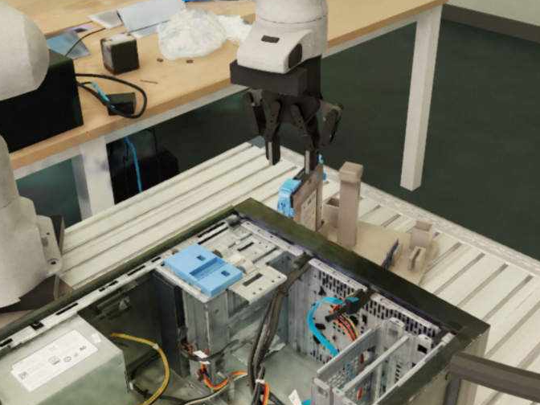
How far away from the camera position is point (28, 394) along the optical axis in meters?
0.687

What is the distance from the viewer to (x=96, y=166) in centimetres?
168.0

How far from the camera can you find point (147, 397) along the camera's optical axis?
881mm

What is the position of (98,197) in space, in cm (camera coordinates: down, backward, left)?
(-1.2, -172.0, 41.0)

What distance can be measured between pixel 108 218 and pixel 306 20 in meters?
0.554

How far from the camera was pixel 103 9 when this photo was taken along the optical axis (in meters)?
2.339

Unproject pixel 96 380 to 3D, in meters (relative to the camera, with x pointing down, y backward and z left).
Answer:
(0.179, -0.722, 0.175)

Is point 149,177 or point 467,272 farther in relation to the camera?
point 149,177

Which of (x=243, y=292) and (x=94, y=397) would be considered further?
(x=243, y=292)

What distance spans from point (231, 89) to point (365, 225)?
83.5 centimetres

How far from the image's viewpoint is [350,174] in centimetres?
106.0

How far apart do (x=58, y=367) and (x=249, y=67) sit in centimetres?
39.2

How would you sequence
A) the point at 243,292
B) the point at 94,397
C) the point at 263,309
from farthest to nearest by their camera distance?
1. the point at 263,309
2. the point at 243,292
3. the point at 94,397

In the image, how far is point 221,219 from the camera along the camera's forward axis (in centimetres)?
92.4

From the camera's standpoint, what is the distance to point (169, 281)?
0.828 metres

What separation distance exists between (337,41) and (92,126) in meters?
0.821

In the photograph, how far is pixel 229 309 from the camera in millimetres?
839
